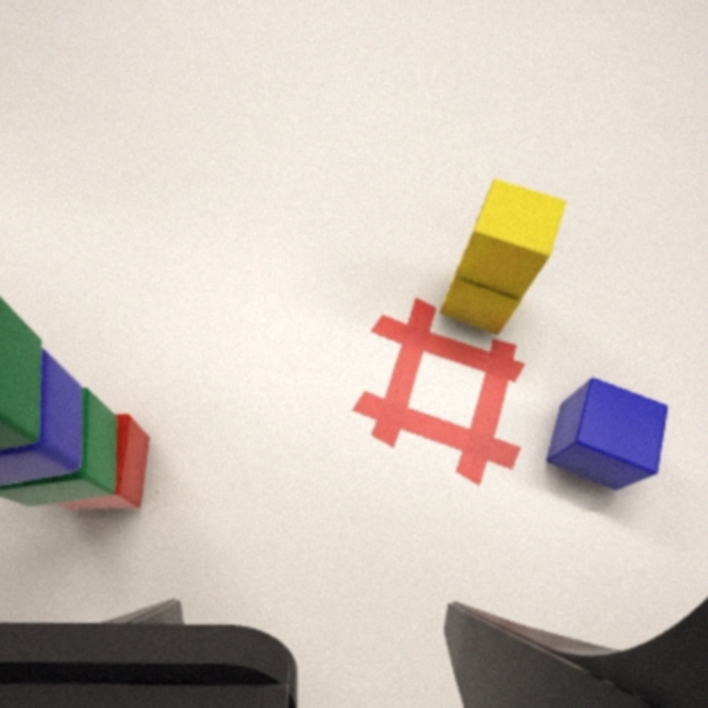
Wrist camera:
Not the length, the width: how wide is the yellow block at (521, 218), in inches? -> 2.0 inches
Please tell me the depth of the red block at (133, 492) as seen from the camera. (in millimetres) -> Depth: 336 millimetres.
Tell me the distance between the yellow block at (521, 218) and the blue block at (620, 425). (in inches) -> Just about 5.7 inches.
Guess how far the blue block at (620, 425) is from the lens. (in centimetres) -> Approximately 33.2 centimetres.
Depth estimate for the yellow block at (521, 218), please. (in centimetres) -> That's 33.8 centimetres.
